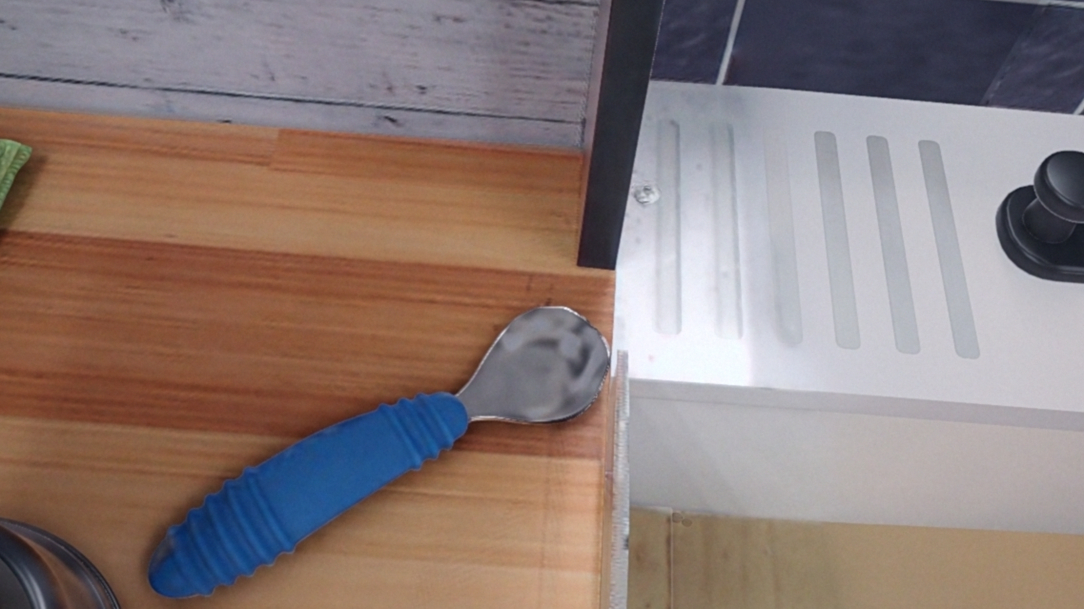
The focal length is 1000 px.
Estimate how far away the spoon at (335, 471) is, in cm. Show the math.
True span ≈ 12.9 cm
Endpoints: (148, 565), (604, 337)
Span in the image = sqrt((604 - 148)^2 + (565 - 337)^2) = 510 px
Depth = focal length * true span / span in the image = 1000 * 12.9 / 510 = 25.3 cm
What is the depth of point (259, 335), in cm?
28.6
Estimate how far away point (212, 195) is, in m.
0.31
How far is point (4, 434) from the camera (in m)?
0.26
